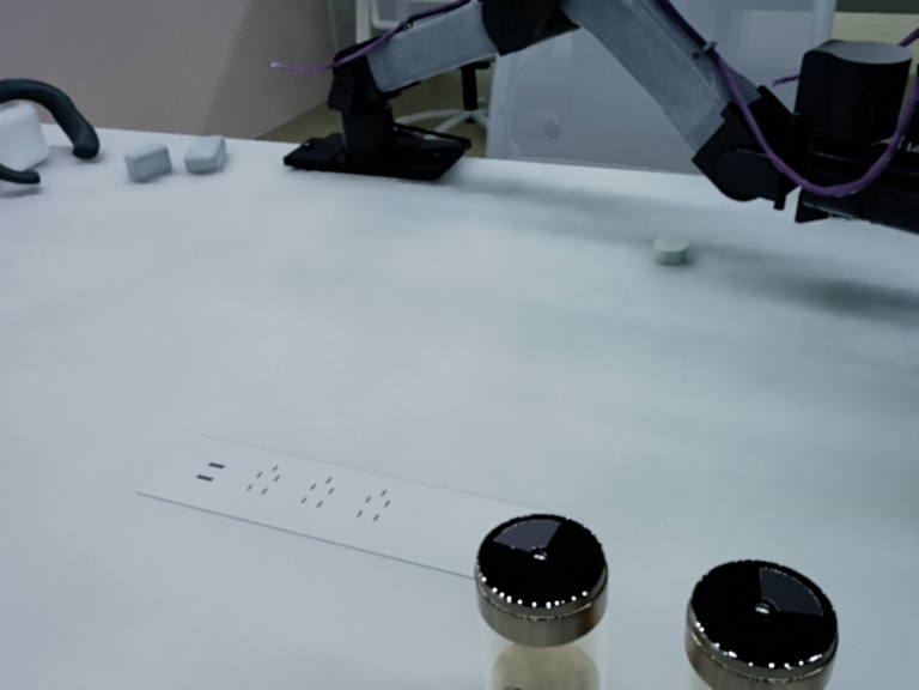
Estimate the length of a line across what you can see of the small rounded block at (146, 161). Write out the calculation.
Real size ≈ 5.3 cm
Edge pixels: (127, 168), (168, 154)
Size in pixels = √((168 - 127)² + (168 - 154)²) = 43 px
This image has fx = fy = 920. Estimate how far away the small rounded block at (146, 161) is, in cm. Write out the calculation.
Distance from the camera = focal length · real size / size in pixels = 920 · 5.3 / 43 = 113.4 cm
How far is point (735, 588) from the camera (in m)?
0.37
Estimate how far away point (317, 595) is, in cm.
54.4
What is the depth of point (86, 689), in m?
0.50
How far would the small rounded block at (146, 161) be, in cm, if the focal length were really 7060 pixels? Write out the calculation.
Distance from the camera = focal length · real size / size in pixels = 7060 · 5.3 / 43 = 870.2 cm
